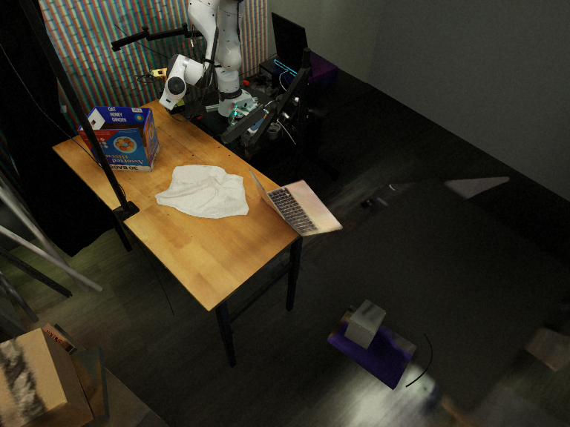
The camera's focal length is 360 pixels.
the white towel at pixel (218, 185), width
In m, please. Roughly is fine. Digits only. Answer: 0.3
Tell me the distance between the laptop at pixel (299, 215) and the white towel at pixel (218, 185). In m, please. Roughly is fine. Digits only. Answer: 0.4
